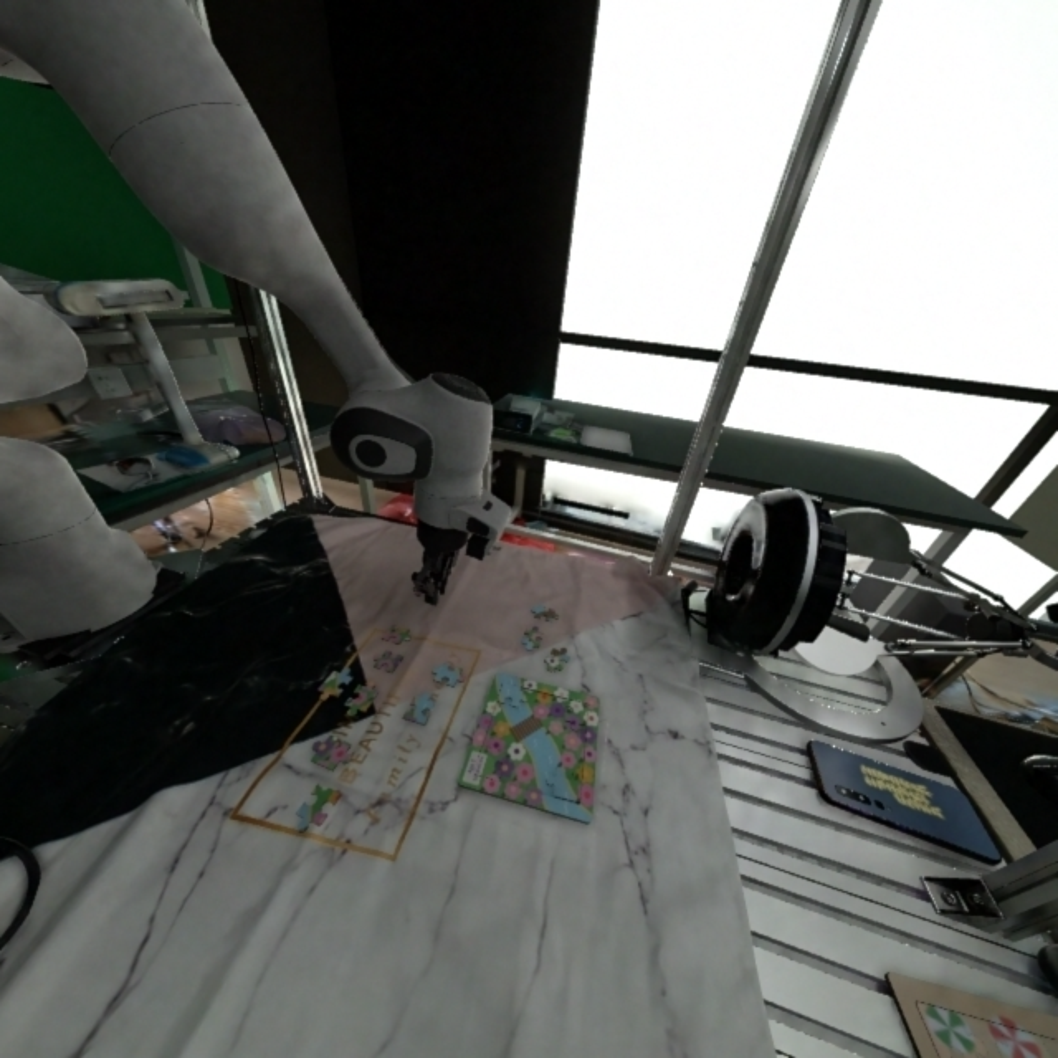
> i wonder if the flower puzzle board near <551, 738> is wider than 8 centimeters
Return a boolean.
True
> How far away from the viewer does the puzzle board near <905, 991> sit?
The puzzle board near <905, 991> sits about 30.9 centimeters away.
